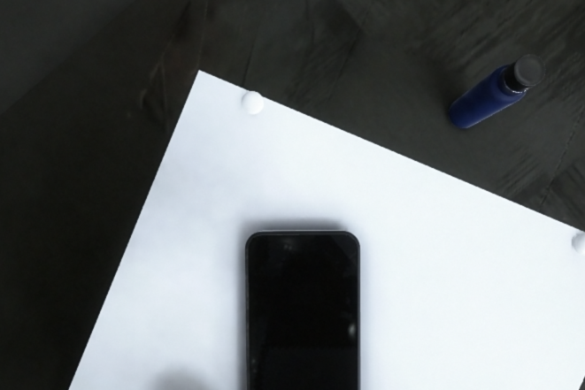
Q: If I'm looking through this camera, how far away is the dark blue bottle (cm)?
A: Approx. 52.2 cm
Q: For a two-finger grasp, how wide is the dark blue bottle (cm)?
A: Approx. 8.9 cm
